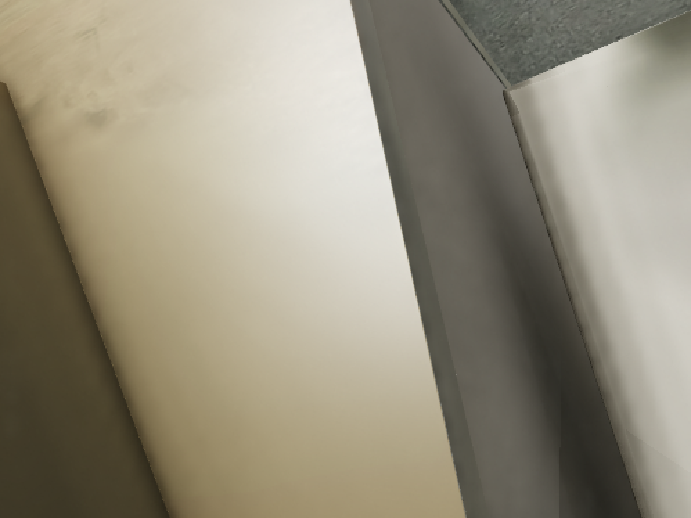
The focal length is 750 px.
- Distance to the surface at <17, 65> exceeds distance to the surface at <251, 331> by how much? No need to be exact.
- ~5 in
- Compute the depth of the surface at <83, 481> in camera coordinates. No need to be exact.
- ~14 in
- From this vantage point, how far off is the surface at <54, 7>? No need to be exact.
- ~20 in
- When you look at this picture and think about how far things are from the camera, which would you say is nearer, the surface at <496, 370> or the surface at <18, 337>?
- the surface at <18, 337>
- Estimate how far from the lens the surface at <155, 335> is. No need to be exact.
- ~16 in
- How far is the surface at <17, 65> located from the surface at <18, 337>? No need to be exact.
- ~9 in
